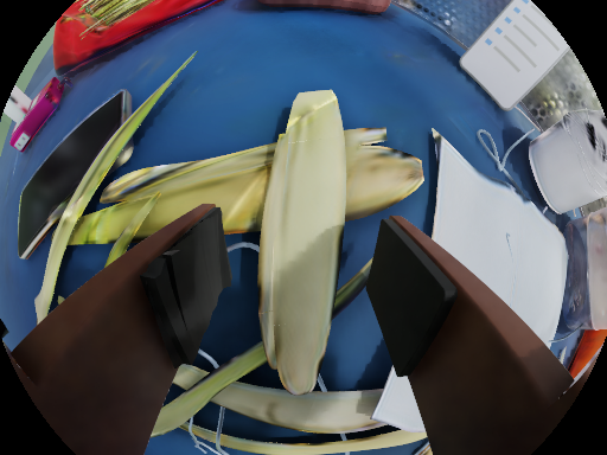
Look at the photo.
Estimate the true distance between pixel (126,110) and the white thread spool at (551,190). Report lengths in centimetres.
about 33.2 centimetres

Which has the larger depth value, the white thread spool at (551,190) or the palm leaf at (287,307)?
the white thread spool

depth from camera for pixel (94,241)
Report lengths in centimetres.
about 8.4 centimetres

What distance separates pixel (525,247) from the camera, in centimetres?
about 9.6 centimetres

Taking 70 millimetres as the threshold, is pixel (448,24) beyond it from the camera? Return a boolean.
true

